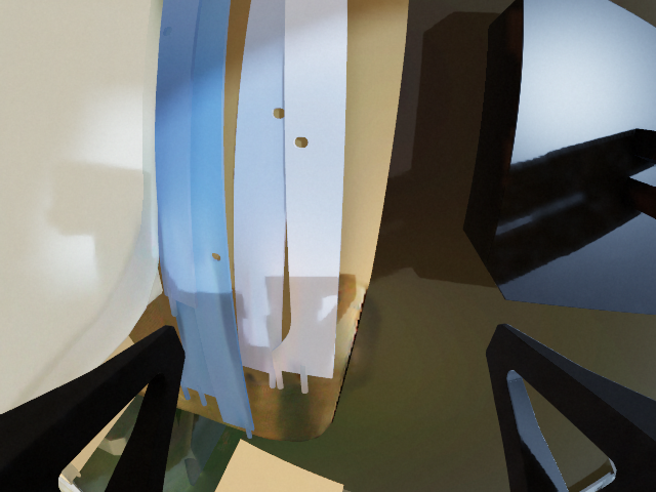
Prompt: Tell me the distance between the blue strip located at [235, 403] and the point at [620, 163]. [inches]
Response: Best guess: 26.7in.

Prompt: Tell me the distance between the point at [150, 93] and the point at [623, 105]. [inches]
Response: Best guess: 26.3in.

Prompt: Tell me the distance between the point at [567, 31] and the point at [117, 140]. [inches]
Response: Best guess: 24.1in.

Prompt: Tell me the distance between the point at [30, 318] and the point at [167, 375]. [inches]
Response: Best guess: 2.3in.

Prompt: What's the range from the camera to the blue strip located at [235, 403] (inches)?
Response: It's 8.6in away.

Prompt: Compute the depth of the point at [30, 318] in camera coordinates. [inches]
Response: Looks like 2.8in.

